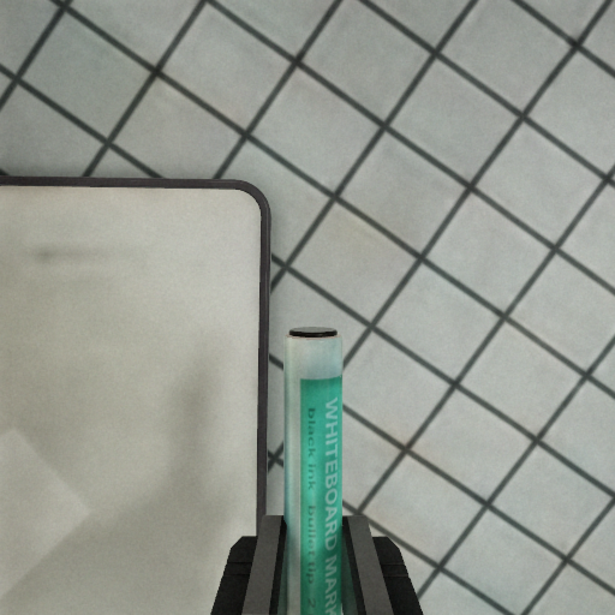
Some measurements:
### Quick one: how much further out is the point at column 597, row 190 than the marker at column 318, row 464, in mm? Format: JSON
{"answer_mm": 89}

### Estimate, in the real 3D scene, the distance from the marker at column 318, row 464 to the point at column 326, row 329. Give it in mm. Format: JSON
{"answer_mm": 33}

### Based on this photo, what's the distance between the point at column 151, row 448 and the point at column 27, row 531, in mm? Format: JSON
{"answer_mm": 68}

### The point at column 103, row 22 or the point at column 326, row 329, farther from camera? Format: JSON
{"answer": "point at column 103, row 22"}

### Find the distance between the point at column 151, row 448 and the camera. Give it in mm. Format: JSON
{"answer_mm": 194}

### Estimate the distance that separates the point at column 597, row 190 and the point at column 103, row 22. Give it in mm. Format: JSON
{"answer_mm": 228}

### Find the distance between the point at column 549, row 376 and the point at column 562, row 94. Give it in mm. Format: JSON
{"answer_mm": 125}

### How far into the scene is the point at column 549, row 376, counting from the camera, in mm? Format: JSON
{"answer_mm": 200}

